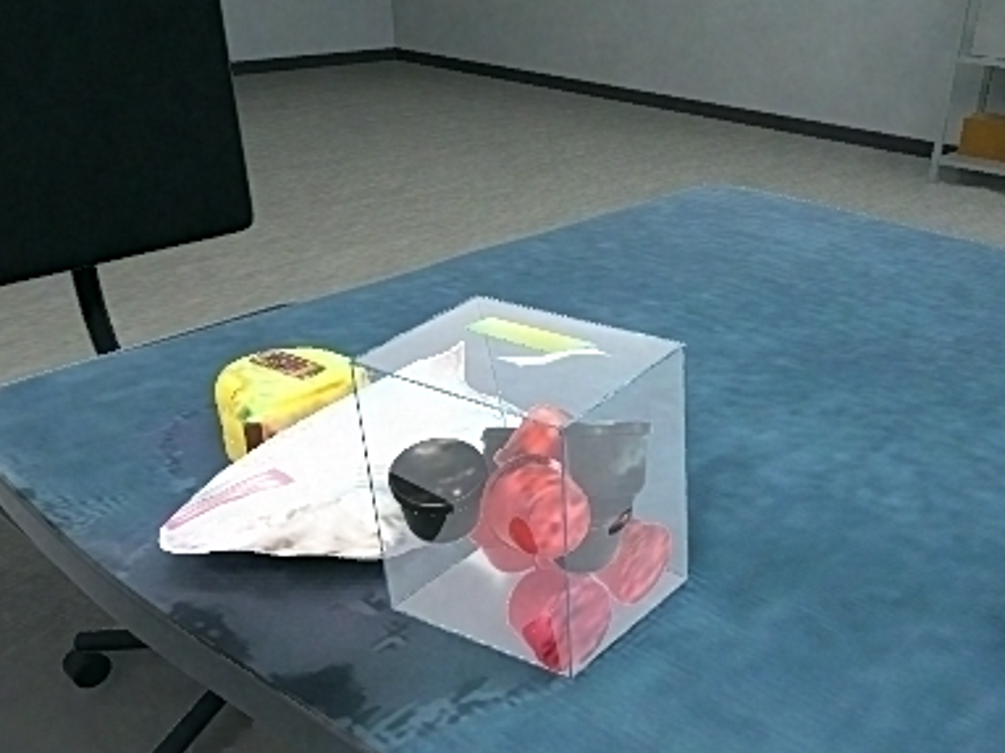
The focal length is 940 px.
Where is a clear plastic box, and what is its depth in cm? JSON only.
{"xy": [492, 423], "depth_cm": 29.4}
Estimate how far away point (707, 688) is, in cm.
34.1
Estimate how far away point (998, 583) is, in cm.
40.3
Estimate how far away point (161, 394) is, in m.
0.519
